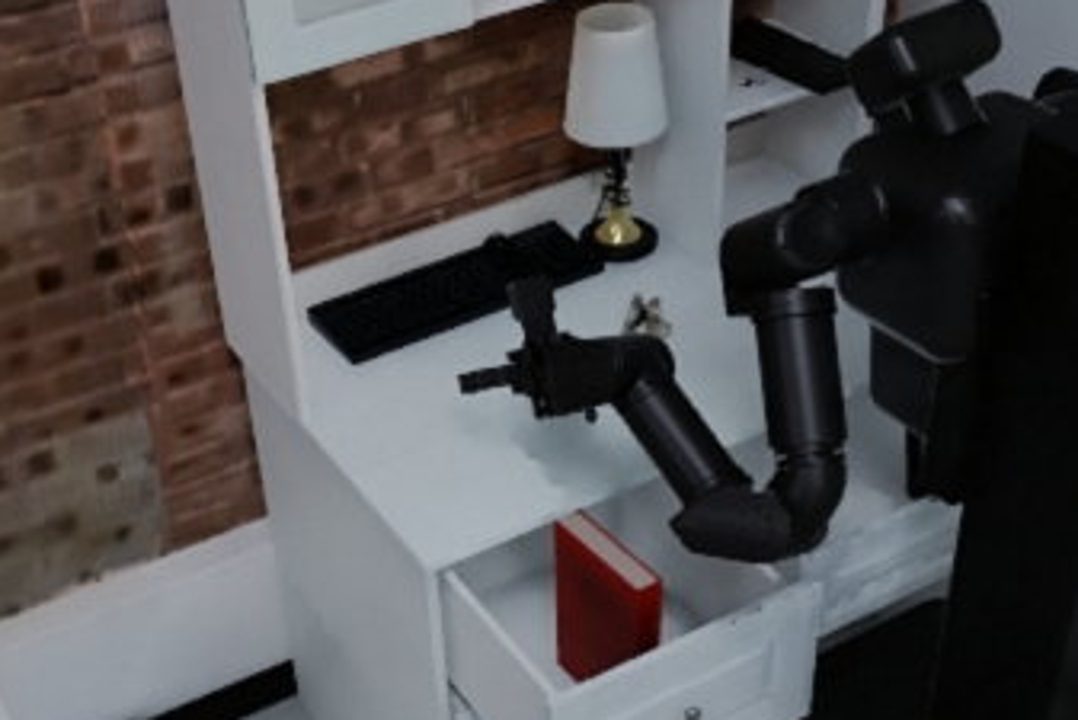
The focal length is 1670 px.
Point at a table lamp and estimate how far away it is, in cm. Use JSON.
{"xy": [615, 94], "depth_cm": 243.3}
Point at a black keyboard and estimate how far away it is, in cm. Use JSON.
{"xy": [455, 302], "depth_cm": 251.0}
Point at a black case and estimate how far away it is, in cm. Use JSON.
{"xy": [804, 56], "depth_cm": 249.8}
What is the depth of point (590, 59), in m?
2.42
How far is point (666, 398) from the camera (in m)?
1.87
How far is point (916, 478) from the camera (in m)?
2.34
